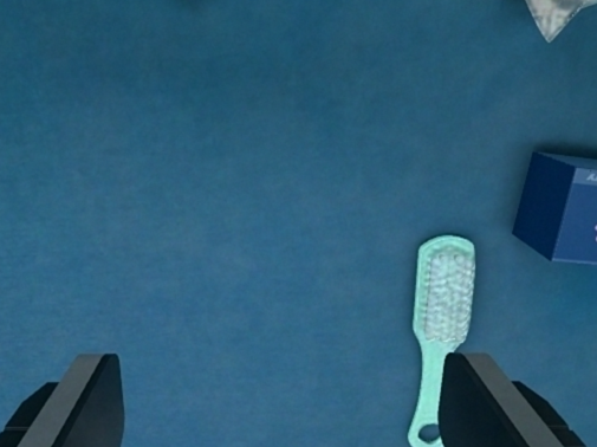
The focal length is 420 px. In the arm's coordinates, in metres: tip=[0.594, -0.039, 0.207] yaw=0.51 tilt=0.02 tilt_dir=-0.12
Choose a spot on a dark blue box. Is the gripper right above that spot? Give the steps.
Dark blue box: at (578, 199)
Going straight down, the gripper lands at: (263, 176)
Offset right in the picture ≈ 0.163 m
Offset up in the picture ≈ -0.004 m
Picture right, in the arm's axes = (cos(yaw), sin(yaw)) = (cos(0.51), sin(0.51)) = (0.873, 0.488)
Picture up, in the arm's axes = (-sin(yaw), cos(yaw)) = (-0.488, 0.873)
Move = offset right × picture right + offset up × picture up = 0.163 × (0.873, 0.488) + (-0.004) × (-0.488, 0.873) = (0.144, 0.076) m
Goal = tip + move = (0.594, -0.039) + (0.144, 0.076) = (0.738, 0.037) m
Distance to move = √(0.144² + 0.076²) = 0.163 m
Lined up (within 0.02 m)? 0.163 ≥ 0.02, so no
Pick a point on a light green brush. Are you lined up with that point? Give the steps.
Light green brush: at (437, 287)
Going straight down, the gripper lands at: (263, 176)
Offset right in the picture ≈ 0.105 m
Offset up in the picture ≈ -0.067 m
Picture right, in the arm's axes = (cos(yaw), sin(yaw)) = (cos(0.51), sin(0.51)) = (0.873, 0.488)
Picture up, in the arm's axes = (-sin(yaw), cos(yaw)) = (-0.488, 0.873)
Move = offset right × picture right + offset up × picture up = 0.105 × (0.873, 0.488) + (-0.067) × (-0.488, 0.873) = (0.124, -0.007) m
Goal = tip + move = (0.594, -0.039) + (0.124, -0.007) = (0.718, -0.046) m
Distance to move = √(0.124² + (-0.007)²) = 0.124 m
Lined up (within 0.02 m)? 0.124 ≥ 0.02, so no
